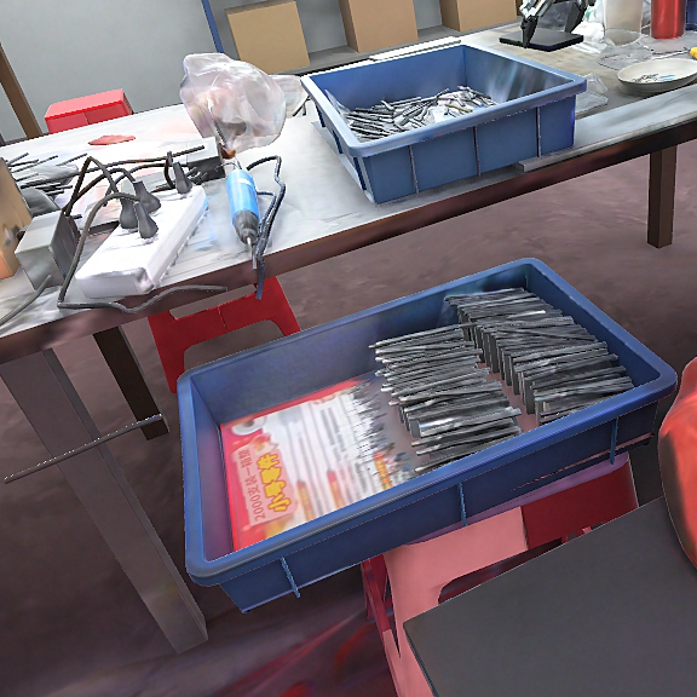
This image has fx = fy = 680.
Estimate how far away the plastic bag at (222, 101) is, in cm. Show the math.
Actual span ≈ 15.5 cm
Edge pixels: (179, 88), (285, 120)
Span in the image = √((285 - 179)² + (120 - 88)²) = 111 px
Distance from the camera = focal length × actual span / span in the image = 680 × 15.5 / 111 = 95.0 cm
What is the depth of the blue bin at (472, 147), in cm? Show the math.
Actual span ≈ 29.1 cm
Edge pixels: (335, 140), (586, 89)
Span in the image = √((586 - 335)² + (140 - 89)²) = 256 px
Distance from the camera = focal length × actual span / span in the image = 680 × 29.1 / 256 = 77.3 cm
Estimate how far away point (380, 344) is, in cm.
75.5
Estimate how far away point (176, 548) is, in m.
1.242
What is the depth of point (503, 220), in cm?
222.3
